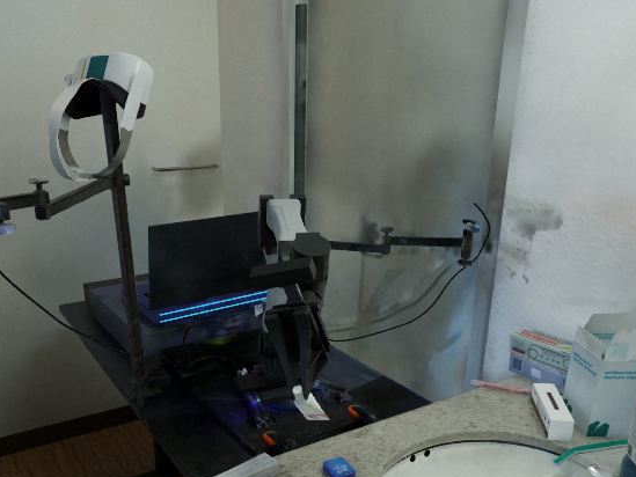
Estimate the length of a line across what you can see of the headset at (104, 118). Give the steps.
Real span ≈ 14.6 cm
Opposite edges: (58, 97), (131, 131)
Span in pixels = √((131 - 58)² + (131 - 97)²) = 81 px
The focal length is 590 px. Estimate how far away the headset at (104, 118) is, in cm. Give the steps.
Depth = focal length · real span / span in pixels = 590 · 14.6 / 81 = 106.3 cm
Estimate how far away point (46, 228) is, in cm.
239.0
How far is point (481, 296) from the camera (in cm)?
150.7
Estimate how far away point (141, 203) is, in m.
2.560
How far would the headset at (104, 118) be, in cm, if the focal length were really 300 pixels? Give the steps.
Depth = focal length · real span / span in pixels = 300 · 14.6 / 81 = 54.1 cm
